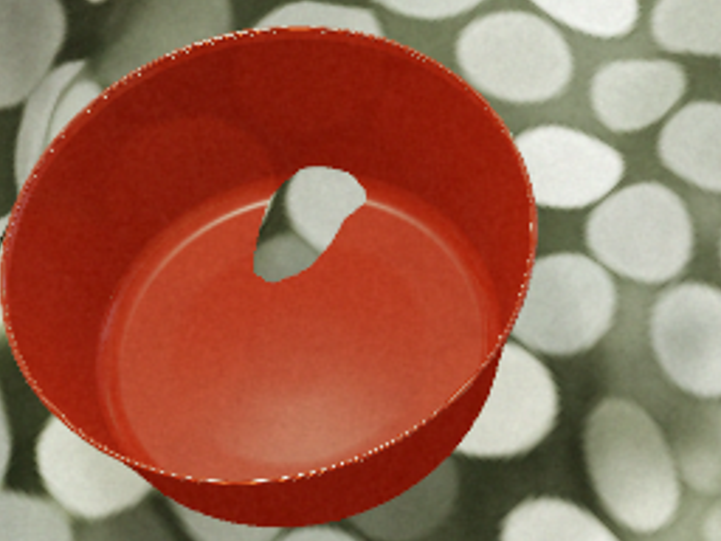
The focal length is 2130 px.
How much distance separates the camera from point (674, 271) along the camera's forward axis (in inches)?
19.92

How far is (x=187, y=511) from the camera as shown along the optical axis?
496mm

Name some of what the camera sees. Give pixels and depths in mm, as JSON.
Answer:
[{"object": "red bowl", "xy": [156, 277], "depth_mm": 519}]

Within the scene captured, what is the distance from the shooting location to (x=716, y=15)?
1.778 feet

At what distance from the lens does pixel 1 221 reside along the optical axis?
54.4 centimetres

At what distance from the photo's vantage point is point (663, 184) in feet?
1.682

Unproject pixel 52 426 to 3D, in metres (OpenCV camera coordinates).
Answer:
(-0.073, 0.037, 0.504)

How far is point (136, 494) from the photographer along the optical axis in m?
0.497

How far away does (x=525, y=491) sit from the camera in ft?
1.596

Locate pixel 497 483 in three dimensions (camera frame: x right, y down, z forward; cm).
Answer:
(3.1, 4.8, 48.4)

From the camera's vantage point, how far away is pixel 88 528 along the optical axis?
49.5 centimetres
